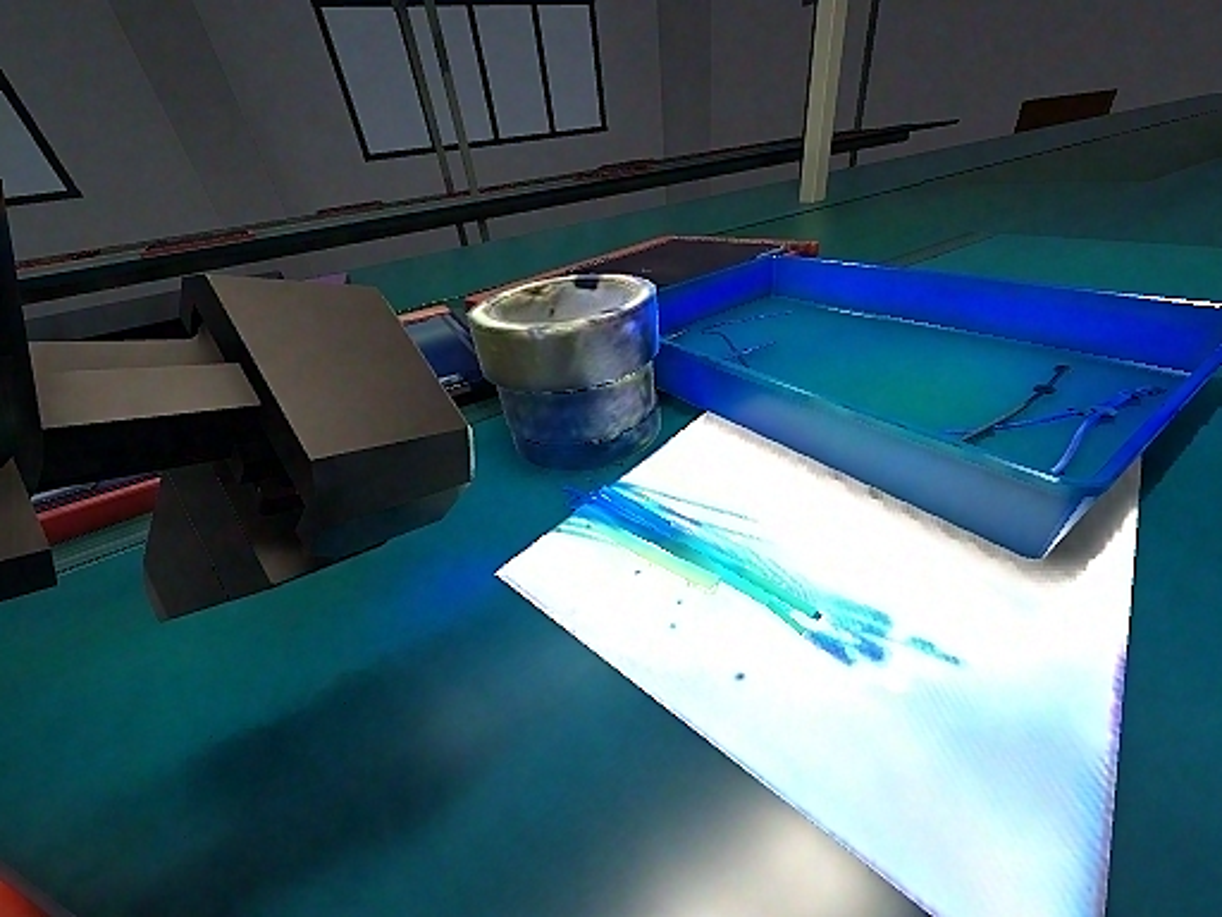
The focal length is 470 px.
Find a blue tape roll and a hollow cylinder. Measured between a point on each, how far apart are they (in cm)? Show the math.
Blue tape roll: at (576, 426), depth: about 26.5 cm
Hollow cylinder: at (504, 330), depth: about 24.0 cm
Difference across the image: about 5.8 cm
Depth difference = 26.5 - 24.0 = 2.5 cm
Straight-line distance = sqrt(difference across the image^2 + depth difference^2) = sqrt(5.8^2 + 2.5^2) = 6.3 cm
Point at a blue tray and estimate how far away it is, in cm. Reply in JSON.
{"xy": [846, 368], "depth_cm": 34.9}
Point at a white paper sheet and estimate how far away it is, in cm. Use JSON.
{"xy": [996, 722], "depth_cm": 14.5}
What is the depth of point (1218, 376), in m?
0.29
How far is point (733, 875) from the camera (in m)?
0.12
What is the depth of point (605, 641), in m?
0.18
